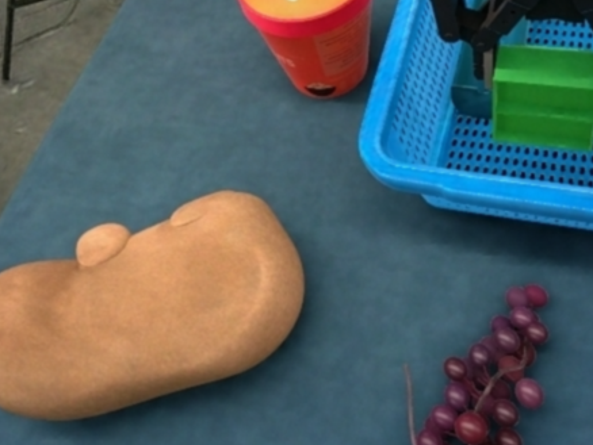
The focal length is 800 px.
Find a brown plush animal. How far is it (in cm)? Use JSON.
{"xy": [217, 265], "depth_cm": 56.4}
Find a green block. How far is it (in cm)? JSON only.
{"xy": [547, 116], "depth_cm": 48.5}
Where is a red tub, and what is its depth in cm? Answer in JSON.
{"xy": [320, 57], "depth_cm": 66.7}
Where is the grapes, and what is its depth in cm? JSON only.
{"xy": [505, 352], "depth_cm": 55.7}
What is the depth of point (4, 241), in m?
0.71
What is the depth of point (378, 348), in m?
0.60
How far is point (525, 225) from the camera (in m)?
0.63
